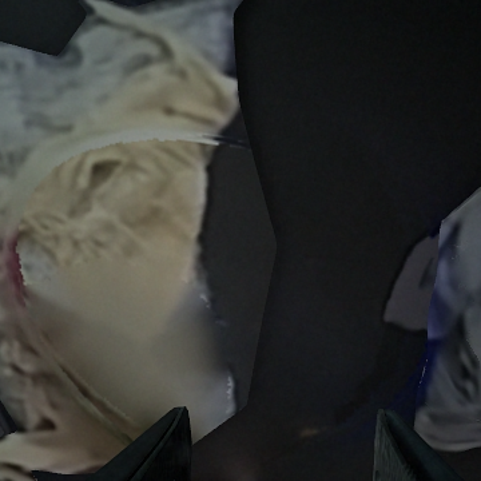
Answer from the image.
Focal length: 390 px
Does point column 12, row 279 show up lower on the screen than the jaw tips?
No.
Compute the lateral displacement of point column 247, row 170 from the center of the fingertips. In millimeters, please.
Looks like 19 millimeters to the left.
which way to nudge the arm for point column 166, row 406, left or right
Left.
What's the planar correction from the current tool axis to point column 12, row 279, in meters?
The sideways and vertical offset from the gripper's axis to point column 12, row 279 is 0.137 meters to the left and 0.011 meters down.
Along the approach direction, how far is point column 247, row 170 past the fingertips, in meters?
About 0.116 meters.
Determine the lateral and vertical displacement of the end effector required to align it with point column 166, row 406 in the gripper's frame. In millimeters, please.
You'd move 64 millimeters to the left and 81 millimeters down.
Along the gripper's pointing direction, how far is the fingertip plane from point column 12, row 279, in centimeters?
Point column 12, row 279 is 10.5 centimeters ahead.
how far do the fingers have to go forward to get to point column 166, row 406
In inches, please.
Around 3.8 inches forward.
